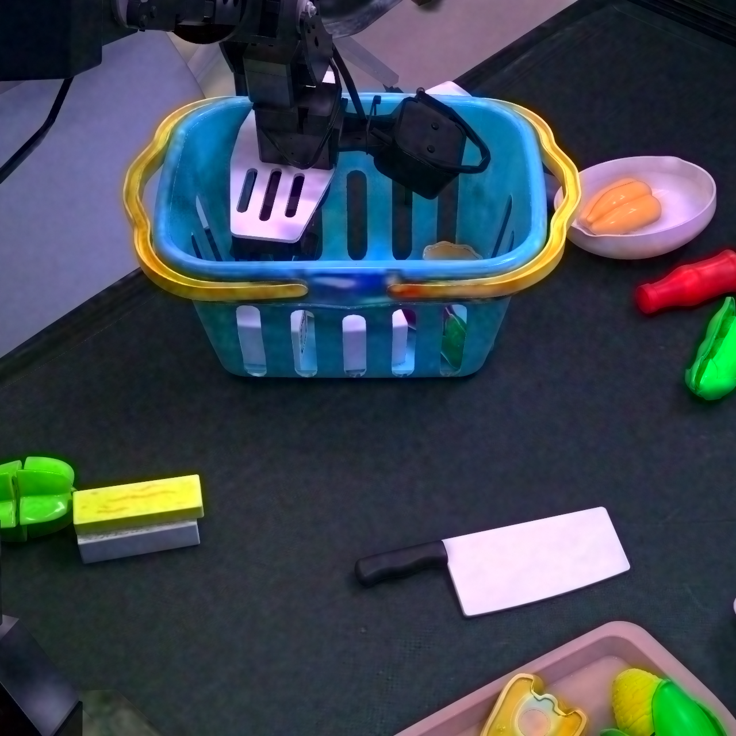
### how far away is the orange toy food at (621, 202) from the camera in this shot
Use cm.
around 99.5 cm

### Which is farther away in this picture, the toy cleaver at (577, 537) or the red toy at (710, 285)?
the red toy

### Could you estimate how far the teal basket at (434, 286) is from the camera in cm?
around 79.4 cm

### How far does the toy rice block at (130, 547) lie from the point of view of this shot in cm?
around 80.4 cm

